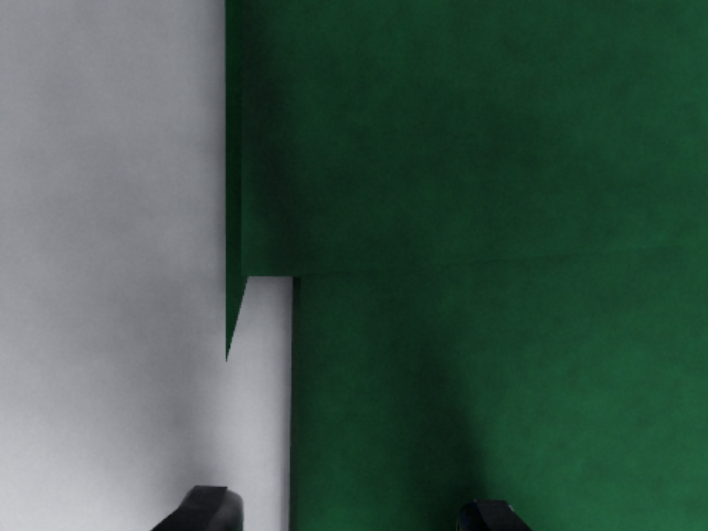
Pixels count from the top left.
depth from camera for the spot at (341,524)
Give it in inches. Answer: 5.0
What distance is the spot at (531,287) from the camera at? Give it in inches. Answer: 4.9
How far is the spot at (496,456) from where the picture was taken? Give it in inches. Answer: 5.0
What distance is there between the spot at (531,287) and the spot at (627,272)? Give it in inches. Answer: 0.5
2.5 inches — is the spot at (545,475) closer than that to the camera? Answer: no
What is the distance between the camera and the spot at (627,272)? Give it in inches. Answer: 4.9
From the camera, how far is the spot at (80,153)? Give it in inches. Answer: 5.2
